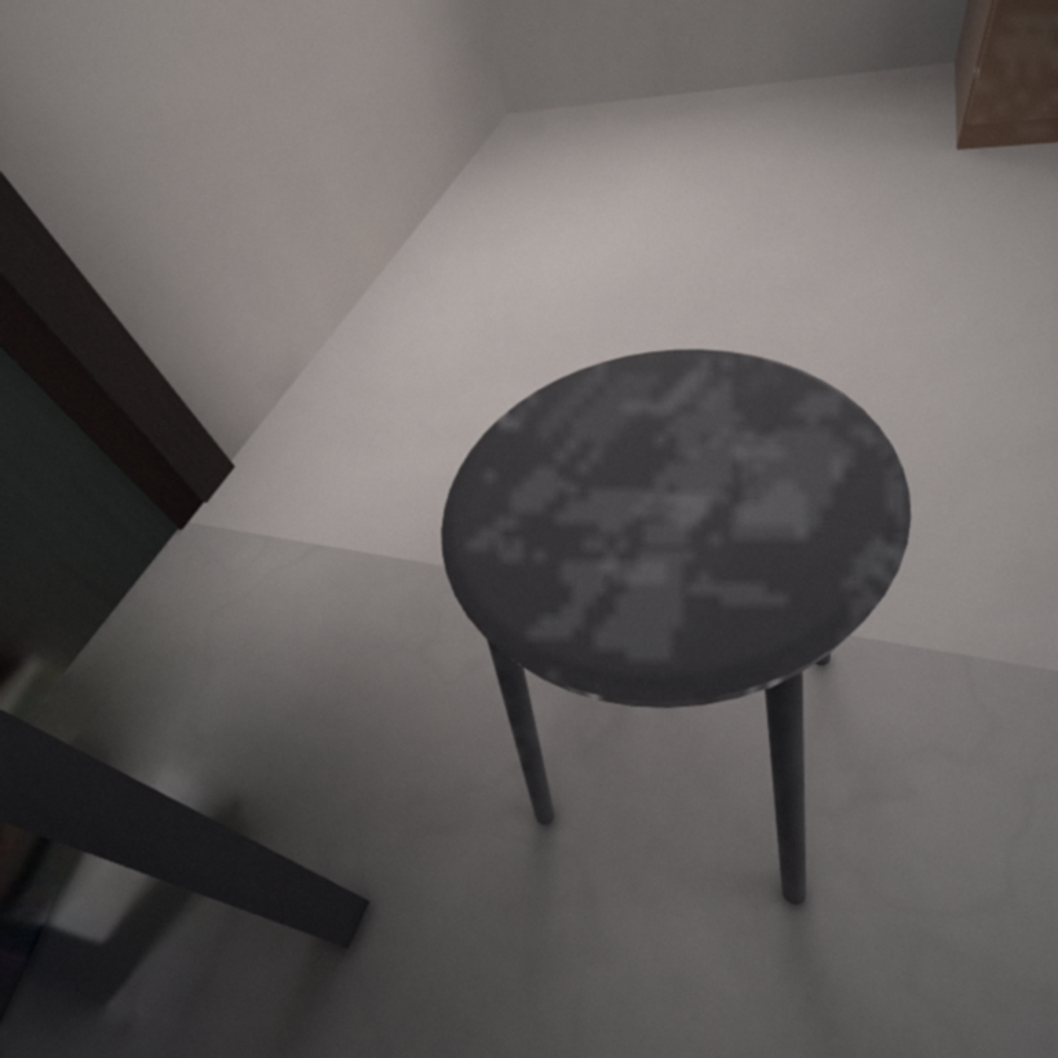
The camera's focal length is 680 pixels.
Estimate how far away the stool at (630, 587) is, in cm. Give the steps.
Physical size: about 27.5 cm
Edges: (440, 533), (836, 647)
Size in the image = sqrt((836 - 440)^2 + (647 - 533)^2) = 412 px
Depth = focal length * physical size / size in the image = 680 * 27.5 / 412 = 45.4 cm
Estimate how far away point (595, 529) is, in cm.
47.2
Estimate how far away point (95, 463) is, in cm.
113.3
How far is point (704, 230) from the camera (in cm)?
155.0
